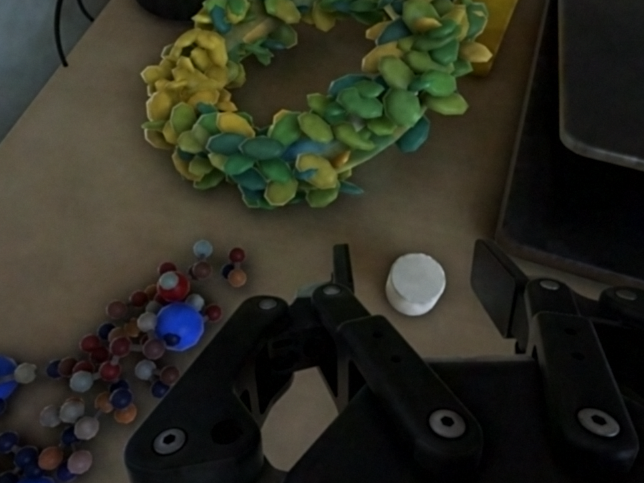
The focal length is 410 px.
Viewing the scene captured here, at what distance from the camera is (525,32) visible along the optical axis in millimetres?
297

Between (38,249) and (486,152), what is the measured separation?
26.3cm

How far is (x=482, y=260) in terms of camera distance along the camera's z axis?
156 mm

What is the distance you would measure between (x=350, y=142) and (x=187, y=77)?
107 millimetres

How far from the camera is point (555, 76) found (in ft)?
0.847

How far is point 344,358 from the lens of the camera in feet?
0.325

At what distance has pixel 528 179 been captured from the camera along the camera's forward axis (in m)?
0.224

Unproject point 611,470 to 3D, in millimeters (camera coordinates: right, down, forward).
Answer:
(46, 36, 65)

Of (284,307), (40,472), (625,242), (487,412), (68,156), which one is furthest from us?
(68,156)

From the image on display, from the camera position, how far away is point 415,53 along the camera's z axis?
0.600 feet

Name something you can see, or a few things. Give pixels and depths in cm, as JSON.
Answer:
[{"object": "yellow green ring", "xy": [342, 136], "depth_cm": 19.1}, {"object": "molecule model", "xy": [163, 315], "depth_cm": 18.5}, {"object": "small white bottle cap", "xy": [408, 287], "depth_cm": 19.2}]

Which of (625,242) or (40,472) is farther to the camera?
(625,242)

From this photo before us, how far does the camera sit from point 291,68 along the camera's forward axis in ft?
0.944

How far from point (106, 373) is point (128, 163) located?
0.132 metres

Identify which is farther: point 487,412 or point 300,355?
point 300,355

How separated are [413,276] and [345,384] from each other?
10.2 centimetres

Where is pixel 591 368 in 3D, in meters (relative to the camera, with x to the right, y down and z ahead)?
(0.053, 0.025, 0.081)

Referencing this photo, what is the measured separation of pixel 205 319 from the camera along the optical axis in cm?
19.9
